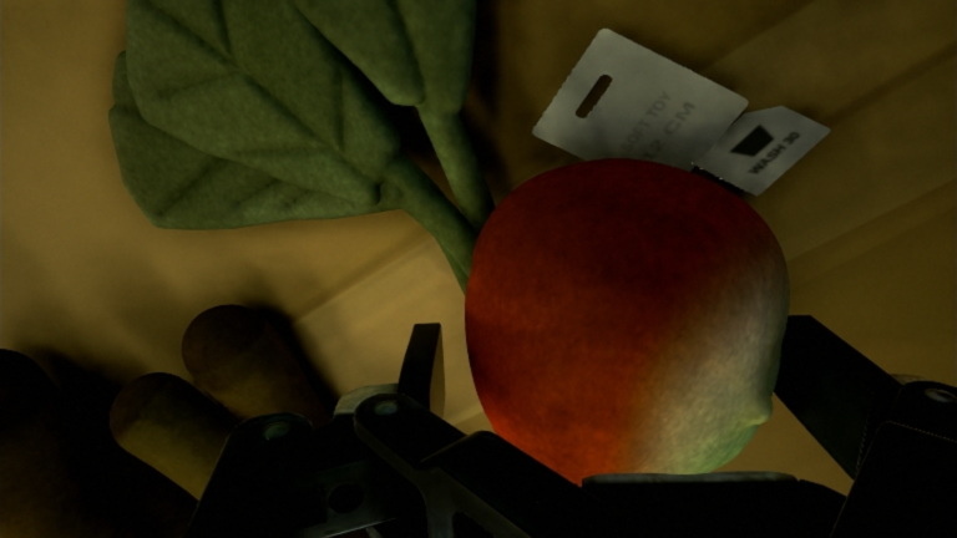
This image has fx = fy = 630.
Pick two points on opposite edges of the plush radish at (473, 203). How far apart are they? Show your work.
Real size ~ 17.2 cm
Opposite edges: (124, 49), (782, 340)
Size in pixels = sqrt((782 - 124)**2 + (340 - 49)**2) = 719 px
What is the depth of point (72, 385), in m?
0.23
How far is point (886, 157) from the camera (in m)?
0.17
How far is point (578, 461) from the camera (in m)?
0.14
